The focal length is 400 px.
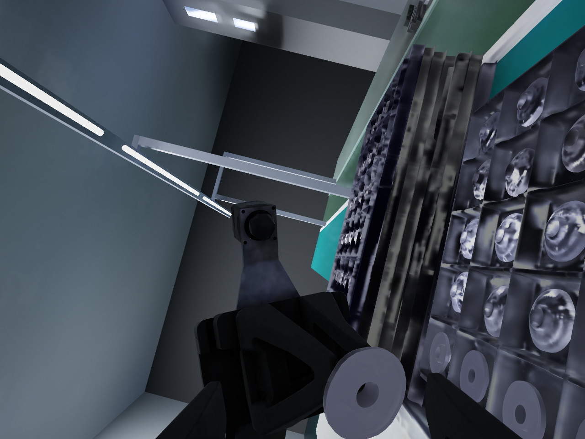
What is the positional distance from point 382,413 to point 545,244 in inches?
6.76

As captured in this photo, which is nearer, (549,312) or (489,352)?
(549,312)

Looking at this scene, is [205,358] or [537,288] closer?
[205,358]

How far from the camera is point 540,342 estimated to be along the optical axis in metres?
0.24

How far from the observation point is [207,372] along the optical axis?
23.6 cm

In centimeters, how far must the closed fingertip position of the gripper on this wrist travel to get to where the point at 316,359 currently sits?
6.6

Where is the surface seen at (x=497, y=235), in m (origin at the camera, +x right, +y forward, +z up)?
(0.164, 0.316, -0.013)

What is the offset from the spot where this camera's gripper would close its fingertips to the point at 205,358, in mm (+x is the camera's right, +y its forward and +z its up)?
(-60, 130, -36)

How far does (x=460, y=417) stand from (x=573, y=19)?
0.41 m

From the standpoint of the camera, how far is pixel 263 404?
210mm

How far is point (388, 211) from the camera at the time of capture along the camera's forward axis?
1.630 feet

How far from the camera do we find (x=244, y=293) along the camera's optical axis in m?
0.26

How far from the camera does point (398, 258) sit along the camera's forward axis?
1.613ft

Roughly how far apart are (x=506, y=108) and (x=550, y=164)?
0.314 feet

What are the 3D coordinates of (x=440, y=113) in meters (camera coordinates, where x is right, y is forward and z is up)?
(0.191, 0.511, 0.137)

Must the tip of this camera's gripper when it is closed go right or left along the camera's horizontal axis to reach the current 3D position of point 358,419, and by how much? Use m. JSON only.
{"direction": "right", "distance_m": 0.019}

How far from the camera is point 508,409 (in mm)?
252

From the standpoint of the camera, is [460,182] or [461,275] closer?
[461,275]

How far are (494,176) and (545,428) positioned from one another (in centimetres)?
20.0

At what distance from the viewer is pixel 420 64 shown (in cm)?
51.0

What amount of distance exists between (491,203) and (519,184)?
3.0cm

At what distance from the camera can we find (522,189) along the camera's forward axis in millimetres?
307

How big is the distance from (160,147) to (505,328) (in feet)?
5.68

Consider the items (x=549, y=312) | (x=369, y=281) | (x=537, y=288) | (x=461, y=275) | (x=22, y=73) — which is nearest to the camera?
(x=549, y=312)

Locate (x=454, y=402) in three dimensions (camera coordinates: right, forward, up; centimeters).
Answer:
(3.5, 8.6, -4.0)

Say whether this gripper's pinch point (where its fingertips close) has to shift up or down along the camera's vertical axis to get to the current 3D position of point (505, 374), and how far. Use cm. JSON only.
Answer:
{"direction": "down", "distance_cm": 5.7}

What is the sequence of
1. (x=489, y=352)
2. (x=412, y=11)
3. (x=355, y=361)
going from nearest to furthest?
(x=355, y=361)
(x=489, y=352)
(x=412, y=11)
